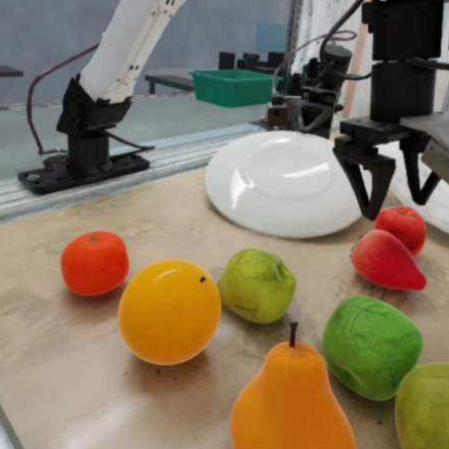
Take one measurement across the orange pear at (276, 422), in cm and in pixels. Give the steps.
Physical size ≈ 6.2 cm
Edge pixels: (232, 440), (335, 398)
Size in pixels = √((335 - 232)² + (440 - 398)²) = 111 px
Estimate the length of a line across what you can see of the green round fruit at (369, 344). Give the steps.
Physical size ≈ 6.8 cm
Edge pixels: (342, 382), (397, 308)
Size in pixels = √((397 - 342)² + (382 - 308)²) = 92 px
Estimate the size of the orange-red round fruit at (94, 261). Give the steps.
Physical size ≈ 5.6 cm
Edge pixels: (87, 233), (102, 293)
Size in pixels = √((102 - 87)² + (293 - 233)²) = 62 px
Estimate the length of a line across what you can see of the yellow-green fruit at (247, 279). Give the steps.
Physical size ≈ 6.6 cm
Edge pixels: (224, 268), (291, 301)
Size in pixels = √((291 - 224)² + (301 - 268)²) = 75 px
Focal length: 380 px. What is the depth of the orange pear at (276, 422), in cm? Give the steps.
Distance = focal length · physical size / size in pixels = 380 · 6.2 / 111 = 21.2 cm
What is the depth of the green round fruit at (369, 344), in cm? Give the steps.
Distance = focal length · physical size / size in pixels = 380 · 6.8 / 92 = 28.1 cm
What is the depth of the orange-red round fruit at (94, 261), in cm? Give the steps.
Distance = focal length · physical size / size in pixels = 380 · 5.6 / 62 = 34.3 cm
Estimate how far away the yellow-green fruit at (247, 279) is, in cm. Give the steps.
Distance = focal length · physical size / size in pixels = 380 · 6.6 / 75 = 33.4 cm
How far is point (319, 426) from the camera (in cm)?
19.3
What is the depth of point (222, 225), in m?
0.502
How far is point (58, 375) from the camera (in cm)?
27.2
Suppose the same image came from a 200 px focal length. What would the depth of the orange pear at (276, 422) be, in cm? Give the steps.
Distance = focal length · physical size / size in pixels = 200 · 6.2 / 111 = 11.2 cm
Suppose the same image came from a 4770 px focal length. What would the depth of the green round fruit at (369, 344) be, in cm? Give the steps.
Distance = focal length · physical size / size in pixels = 4770 · 6.8 / 92 = 352.6 cm
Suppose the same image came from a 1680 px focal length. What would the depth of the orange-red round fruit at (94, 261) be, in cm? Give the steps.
Distance = focal length · physical size / size in pixels = 1680 · 5.6 / 62 = 151.7 cm
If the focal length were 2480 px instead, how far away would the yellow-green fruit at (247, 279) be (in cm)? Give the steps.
Distance = focal length · physical size / size in pixels = 2480 · 6.6 / 75 = 218.2 cm
